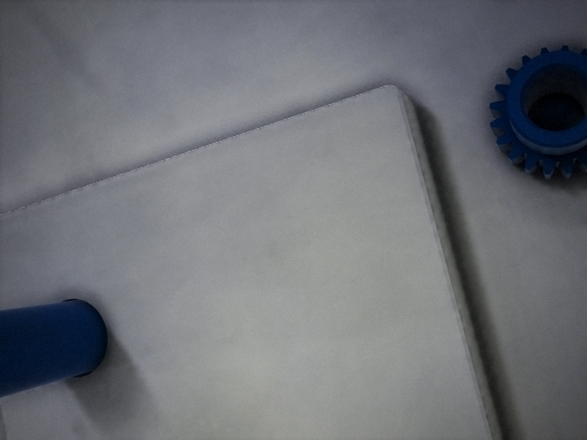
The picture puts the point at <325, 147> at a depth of 131 mm.
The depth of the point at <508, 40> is 133 mm.
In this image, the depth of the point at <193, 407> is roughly 139 mm.
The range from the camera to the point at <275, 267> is 134 mm.
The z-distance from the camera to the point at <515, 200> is 131 mm.
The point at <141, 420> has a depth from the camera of 143 mm.
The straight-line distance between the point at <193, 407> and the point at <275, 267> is 34 mm.
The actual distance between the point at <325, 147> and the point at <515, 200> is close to 38 mm.
